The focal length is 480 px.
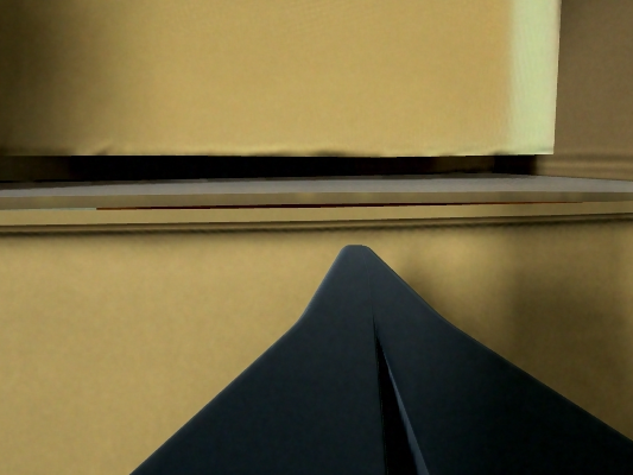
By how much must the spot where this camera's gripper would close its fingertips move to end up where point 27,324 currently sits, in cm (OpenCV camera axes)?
(-7.7, 1.5, 3.5)

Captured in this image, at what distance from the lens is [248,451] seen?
2.8 cm

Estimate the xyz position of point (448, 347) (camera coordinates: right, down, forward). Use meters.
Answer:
(0.011, 0.009, 0.041)

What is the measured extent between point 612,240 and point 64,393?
156 millimetres

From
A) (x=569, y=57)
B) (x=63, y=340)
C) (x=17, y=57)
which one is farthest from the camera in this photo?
(x=569, y=57)

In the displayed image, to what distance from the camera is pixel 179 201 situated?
0.13m

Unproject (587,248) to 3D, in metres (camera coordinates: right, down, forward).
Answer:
(0.080, 0.003, 0.139)

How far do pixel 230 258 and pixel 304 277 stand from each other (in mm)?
20

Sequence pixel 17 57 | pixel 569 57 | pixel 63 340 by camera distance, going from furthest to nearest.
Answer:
pixel 569 57 → pixel 17 57 → pixel 63 340

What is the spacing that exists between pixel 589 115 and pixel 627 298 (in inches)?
7.68

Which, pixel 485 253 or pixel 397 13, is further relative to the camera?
pixel 397 13

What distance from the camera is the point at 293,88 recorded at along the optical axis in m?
0.23

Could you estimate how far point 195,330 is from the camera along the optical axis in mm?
125

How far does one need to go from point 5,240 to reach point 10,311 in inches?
0.68

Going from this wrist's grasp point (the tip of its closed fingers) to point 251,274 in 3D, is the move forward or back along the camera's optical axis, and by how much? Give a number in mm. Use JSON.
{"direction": "forward", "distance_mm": 42}

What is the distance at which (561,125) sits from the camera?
12.68 inches

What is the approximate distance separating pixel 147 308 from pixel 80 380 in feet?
0.08

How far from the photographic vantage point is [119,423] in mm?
123

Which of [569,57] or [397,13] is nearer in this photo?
[397,13]

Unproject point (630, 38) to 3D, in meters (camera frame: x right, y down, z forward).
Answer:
(0.173, -0.110, 0.261)

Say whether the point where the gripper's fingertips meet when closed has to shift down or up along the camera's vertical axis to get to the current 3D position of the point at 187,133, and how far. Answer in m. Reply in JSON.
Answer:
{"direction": "up", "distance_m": 0.054}

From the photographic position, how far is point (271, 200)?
13.4 centimetres

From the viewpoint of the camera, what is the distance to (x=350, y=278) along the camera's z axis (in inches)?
2.38

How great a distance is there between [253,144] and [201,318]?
0.401ft

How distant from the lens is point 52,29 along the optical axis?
213 millimetres

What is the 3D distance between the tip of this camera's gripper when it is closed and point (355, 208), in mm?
39

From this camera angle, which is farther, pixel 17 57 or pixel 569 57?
pixel 569 57
